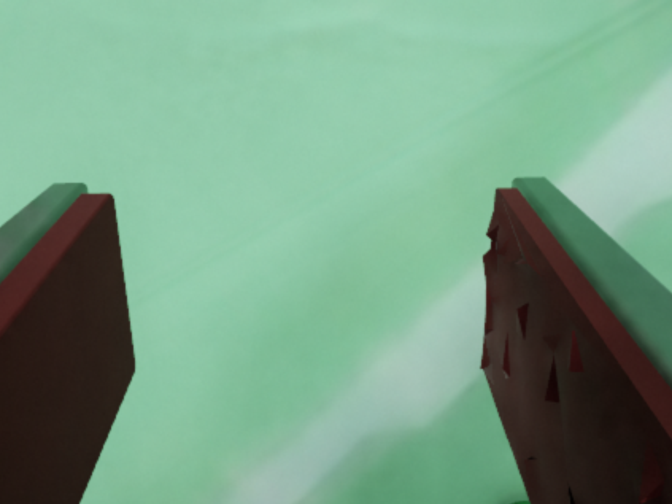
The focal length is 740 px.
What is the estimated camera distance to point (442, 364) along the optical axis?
13.9 cm

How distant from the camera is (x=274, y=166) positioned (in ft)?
0.43

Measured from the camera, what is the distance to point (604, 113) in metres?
0.13

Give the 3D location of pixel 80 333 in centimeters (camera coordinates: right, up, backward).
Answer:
(-2.2, -0.7, -6.5)

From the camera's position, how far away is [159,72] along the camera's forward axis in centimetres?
13.0

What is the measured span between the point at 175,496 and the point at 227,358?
3.1 centimetres

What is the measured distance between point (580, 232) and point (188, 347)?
0.09 m

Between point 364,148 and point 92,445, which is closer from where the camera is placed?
point 92,445

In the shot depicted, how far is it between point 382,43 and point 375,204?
0.03 metres

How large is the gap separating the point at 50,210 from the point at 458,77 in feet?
0.27

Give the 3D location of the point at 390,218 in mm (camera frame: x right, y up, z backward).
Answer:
(10, 6, -134)

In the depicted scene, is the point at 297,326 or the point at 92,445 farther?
the point at 297,326

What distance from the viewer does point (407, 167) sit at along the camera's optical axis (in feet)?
0.43

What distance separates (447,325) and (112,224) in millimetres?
78

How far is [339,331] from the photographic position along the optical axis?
0.14m

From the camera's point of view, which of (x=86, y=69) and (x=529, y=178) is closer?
(x=529, y=178)

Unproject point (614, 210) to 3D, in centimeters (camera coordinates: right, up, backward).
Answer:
(5.0, 0.7, -13.3)

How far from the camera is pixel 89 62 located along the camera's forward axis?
0.13 meters

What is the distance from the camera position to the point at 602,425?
0.149 feet

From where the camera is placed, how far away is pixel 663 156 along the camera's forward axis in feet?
0.43

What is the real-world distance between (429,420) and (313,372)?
0.02 metres
